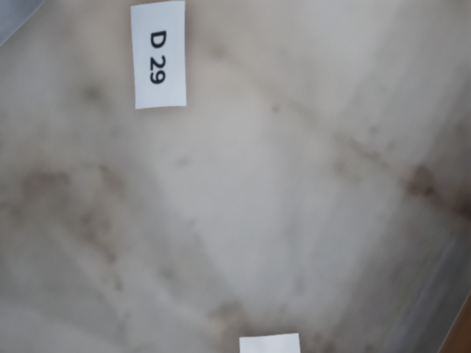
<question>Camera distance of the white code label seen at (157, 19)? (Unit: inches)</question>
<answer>7 inches</answer>
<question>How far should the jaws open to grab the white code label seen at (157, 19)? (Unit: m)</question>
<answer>0.02 metres</answer>
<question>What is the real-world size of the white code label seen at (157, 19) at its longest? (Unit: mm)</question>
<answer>37 millimetres</answer>
